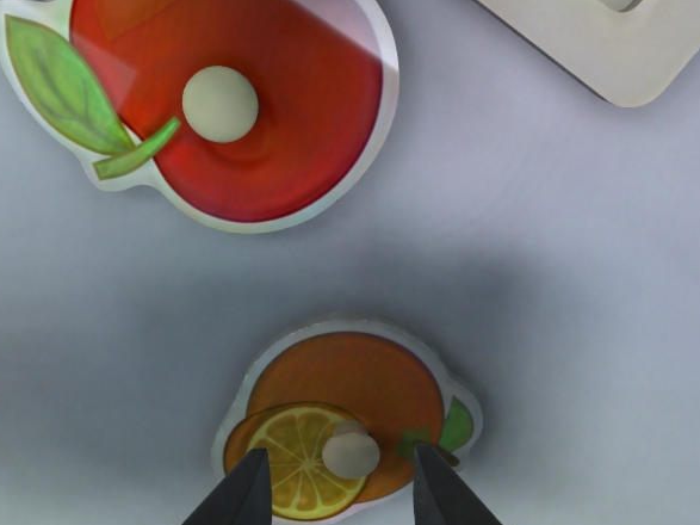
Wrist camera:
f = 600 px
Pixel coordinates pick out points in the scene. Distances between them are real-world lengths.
The direct distance between the point at (x=323, y=59) and the point at (x=84, y=316) works out to 3.1 inches.
The estimated depth of the point at (x=84, y=316) from the camera is 5.3 inches.
Between the point at (x=33, y=251) and the point at (x=212, y=104), the one closer to the camera is the point at (x=212, y=104).
Looking through the camera, the point at (x=310, y=217) is about 4.8 inches away.
The point at (x=124, y=164) sits 4.6 inches from the camera.
The distance from the camera to the point at (x=167, y=59) is 4.3 inches.
The camera is separated from the point at (x=323, y=59) by 4.3 inches.
